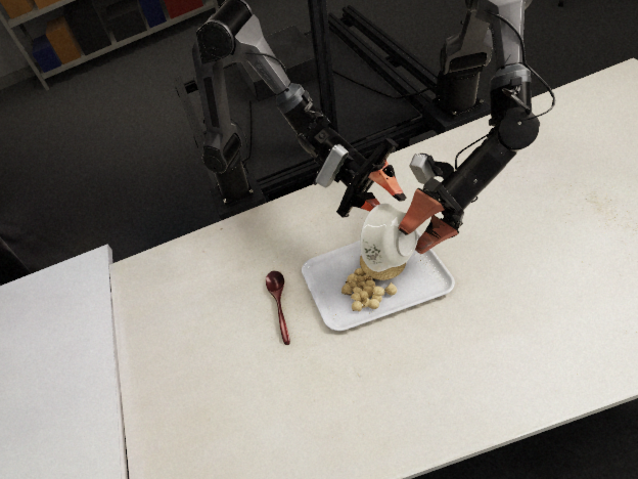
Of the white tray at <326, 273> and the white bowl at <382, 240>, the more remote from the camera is the white tray.
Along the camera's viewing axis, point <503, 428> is 70.4 cm out.
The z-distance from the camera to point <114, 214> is 232.7 cm.
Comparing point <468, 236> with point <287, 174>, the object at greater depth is point <287, 174>.
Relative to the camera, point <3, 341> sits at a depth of 90.8 cm.
